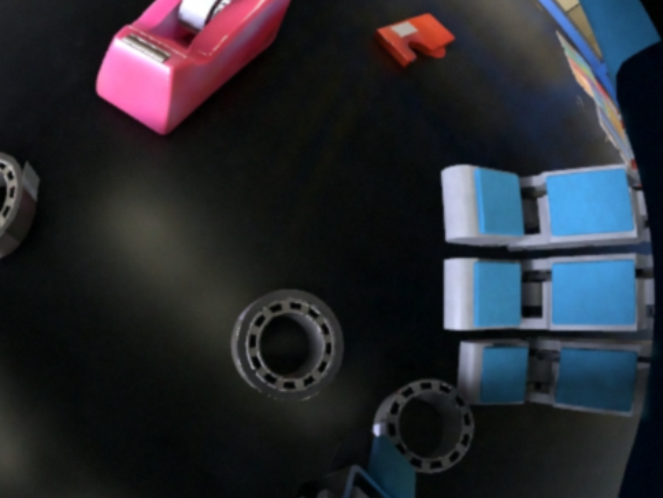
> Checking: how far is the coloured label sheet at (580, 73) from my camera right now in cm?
46.8
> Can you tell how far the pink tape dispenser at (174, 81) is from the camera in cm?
12.0
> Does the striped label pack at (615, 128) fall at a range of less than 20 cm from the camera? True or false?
false
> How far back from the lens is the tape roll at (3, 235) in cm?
8.8
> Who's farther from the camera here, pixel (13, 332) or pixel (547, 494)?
pixel (547, 494)
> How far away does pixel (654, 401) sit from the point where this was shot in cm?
1.0
